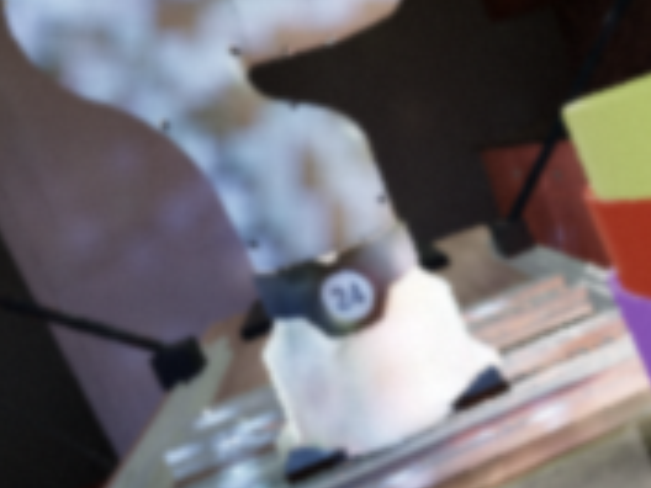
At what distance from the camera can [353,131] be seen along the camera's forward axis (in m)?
0.495

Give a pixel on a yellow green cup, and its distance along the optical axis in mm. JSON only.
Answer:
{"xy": [626, 149], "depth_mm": 104}

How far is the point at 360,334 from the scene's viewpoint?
18.86 inches

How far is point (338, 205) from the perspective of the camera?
47.7 centimetres

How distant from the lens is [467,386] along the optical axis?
50.4 centimetres

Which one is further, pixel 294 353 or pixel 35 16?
pixel 294 353

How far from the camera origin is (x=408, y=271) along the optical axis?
49.7 centimetres

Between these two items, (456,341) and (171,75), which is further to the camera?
(456,341)

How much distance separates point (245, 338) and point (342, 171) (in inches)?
28.24

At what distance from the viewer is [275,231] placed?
482 millimetres

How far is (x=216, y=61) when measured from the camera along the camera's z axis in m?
0.466

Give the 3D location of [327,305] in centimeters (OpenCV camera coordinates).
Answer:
(0.4, 4.3, 47.5)

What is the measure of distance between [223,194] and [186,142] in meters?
0.040

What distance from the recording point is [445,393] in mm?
489

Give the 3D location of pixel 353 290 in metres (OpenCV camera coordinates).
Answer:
(0.021, 0.033, 0.472)

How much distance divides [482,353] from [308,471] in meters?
0.170

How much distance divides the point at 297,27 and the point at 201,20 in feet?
0.197

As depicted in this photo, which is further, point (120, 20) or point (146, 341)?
point (146, 341)
